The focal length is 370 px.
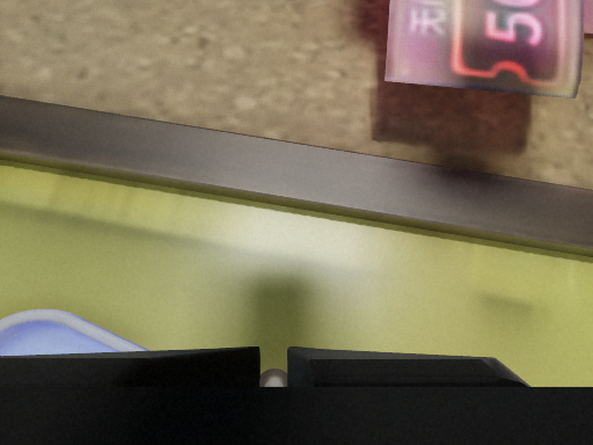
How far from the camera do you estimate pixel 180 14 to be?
0.181 meters

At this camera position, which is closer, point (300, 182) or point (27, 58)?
point (300, 182)

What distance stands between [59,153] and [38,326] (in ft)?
0.233

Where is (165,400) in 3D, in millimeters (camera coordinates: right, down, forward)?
(-9, 13, 27)

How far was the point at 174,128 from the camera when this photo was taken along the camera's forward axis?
0.161m

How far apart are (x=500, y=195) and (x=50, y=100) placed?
202 millimetres

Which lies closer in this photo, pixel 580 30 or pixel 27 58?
pixel 580 30

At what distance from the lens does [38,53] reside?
0.579 feet

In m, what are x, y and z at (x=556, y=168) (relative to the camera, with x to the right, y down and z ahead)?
(0.112, -0.023, 0.161)

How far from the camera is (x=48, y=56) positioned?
176mm

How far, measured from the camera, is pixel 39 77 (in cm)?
17.3

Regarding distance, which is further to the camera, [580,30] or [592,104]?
[592,104]

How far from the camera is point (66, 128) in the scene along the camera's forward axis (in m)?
0.161

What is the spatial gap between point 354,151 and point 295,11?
0.079 m

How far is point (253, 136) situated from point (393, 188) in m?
0.063

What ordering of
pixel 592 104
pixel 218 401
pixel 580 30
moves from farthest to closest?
pixel 592 104
pixel 580 30
pixel 218 401

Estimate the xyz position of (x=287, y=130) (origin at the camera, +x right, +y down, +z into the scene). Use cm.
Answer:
(-0.4, -4.1, 16.6)

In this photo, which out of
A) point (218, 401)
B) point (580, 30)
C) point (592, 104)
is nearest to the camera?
point (218, 401)

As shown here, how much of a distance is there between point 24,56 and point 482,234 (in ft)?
0.731

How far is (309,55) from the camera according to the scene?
0.175 metres

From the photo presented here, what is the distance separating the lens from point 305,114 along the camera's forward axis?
0.551 ft

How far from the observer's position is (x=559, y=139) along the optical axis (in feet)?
0.538

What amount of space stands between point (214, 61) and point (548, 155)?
6.13 inches
